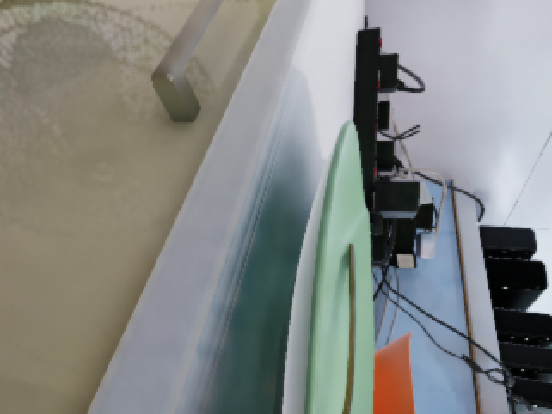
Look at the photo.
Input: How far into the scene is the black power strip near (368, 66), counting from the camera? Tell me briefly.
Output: About 18.2 inches.
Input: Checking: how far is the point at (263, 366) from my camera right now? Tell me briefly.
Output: 5.2 inches or so.
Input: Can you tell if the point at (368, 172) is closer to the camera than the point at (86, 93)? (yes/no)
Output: No.
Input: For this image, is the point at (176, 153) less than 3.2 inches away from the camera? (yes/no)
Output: No.
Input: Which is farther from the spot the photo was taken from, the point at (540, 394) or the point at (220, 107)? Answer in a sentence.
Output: The point at (540, 394) is more distant.
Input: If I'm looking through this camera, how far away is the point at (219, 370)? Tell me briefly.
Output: Somewhere near 3.7 inches.
